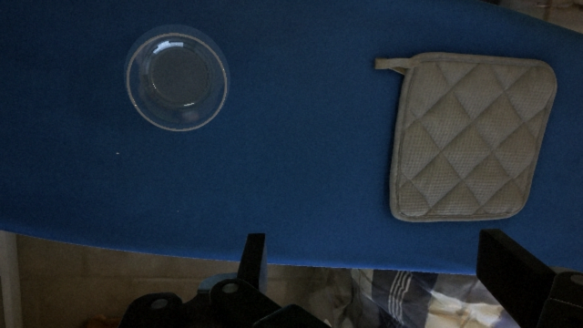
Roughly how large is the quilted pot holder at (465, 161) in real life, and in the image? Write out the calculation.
True size ≈ 21.3 cm
Opposite edges: (464, 53), (468, 221)
Apparent size = sqrt((468 - 464)^2 + (221 - 53)^2) = 168 px
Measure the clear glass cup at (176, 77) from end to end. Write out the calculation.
True size ≈ 7.6 cm
Opposite edges: (123, 77), (230, 77)
Apparent size = 230 - 123 = 107 px
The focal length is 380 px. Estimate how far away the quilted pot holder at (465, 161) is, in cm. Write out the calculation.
Distance = focal length * true size / apparent size = 380 * 21.3 / 168 = 48.2 cm
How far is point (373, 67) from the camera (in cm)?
42.1
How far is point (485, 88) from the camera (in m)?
0.449
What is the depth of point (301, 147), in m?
0.430
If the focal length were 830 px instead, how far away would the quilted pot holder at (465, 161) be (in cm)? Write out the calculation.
Distance = focal length * true size / apparent size = 830 * 21.3 / 168 = 105.2 cm
